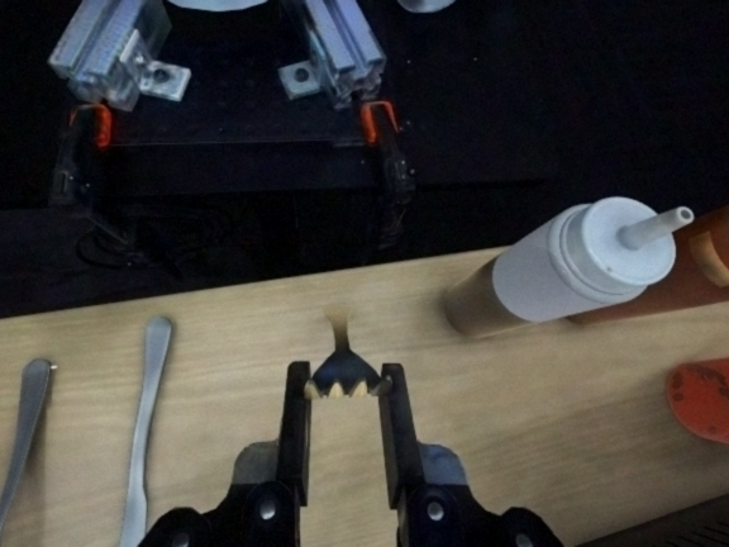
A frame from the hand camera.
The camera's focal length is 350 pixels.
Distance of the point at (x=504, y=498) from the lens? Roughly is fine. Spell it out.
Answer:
Twenty-six centimetres.
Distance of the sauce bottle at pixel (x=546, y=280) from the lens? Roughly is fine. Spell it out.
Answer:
Seventeen centimetres.
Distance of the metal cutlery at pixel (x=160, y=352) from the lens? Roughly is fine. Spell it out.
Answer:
Twenty-five centimetres.
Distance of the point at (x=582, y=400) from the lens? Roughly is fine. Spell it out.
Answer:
Twenty-nine centimetres.
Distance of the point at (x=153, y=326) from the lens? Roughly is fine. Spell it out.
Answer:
Twenty-five centimetres.
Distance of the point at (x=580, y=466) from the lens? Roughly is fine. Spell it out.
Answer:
Twenty-seven centimetres.
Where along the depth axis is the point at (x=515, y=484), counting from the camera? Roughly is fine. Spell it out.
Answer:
Twenty-six centimetres.
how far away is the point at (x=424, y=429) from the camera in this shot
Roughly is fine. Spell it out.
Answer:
Twenty-six centimetres.
